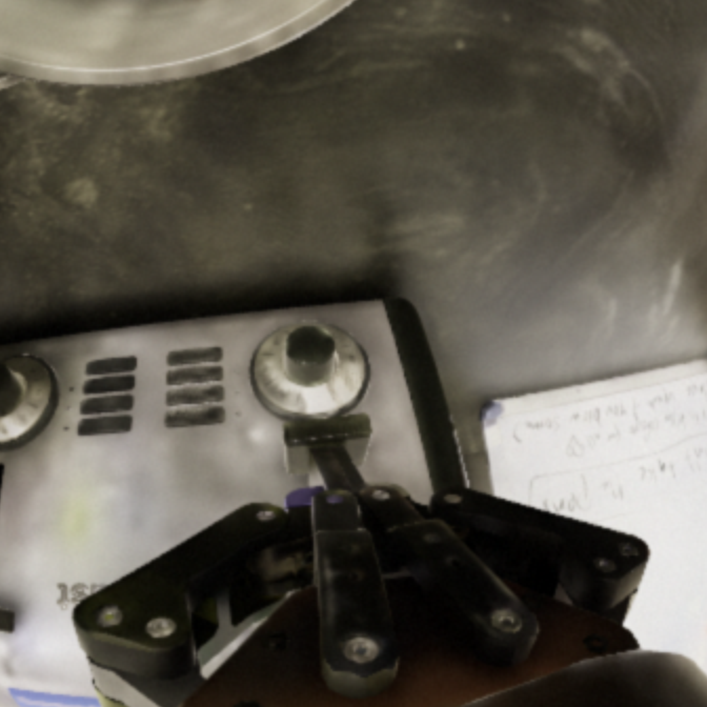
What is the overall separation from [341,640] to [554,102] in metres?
0.199

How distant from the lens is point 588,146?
19.2 cm

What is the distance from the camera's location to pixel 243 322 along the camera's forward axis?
22.0cm

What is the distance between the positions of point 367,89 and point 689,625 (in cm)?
49.1

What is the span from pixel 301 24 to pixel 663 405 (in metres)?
0.430

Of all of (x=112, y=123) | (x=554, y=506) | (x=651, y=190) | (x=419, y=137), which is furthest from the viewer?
(x=554, y=506)

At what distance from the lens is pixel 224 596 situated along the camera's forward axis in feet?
0.307

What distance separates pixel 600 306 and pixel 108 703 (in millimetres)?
326

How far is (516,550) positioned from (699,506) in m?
0.391

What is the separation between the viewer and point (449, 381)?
33.9cm

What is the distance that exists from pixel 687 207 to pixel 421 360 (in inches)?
7.44

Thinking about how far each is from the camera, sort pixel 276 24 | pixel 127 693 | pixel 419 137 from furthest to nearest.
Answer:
pixel 419 137 → pixel 276 24 → pixel 127 693

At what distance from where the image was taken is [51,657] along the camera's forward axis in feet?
0.416

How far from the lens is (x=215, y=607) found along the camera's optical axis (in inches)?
3.61

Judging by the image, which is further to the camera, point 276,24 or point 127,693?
point 276,24

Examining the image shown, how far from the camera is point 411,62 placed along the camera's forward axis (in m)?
0.151

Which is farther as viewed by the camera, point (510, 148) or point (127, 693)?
point (510, 148)

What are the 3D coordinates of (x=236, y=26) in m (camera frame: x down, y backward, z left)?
(-0.075, -0.092, 0.022)

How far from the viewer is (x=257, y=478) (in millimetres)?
178

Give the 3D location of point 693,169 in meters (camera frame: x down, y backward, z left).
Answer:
(-0.098, -0.209, -0.188)

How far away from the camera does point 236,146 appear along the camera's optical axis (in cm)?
16.5

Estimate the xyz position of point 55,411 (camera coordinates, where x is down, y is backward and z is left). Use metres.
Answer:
(0.025, -0.184, 0.129)

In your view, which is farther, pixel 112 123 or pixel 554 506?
pixel 554 506
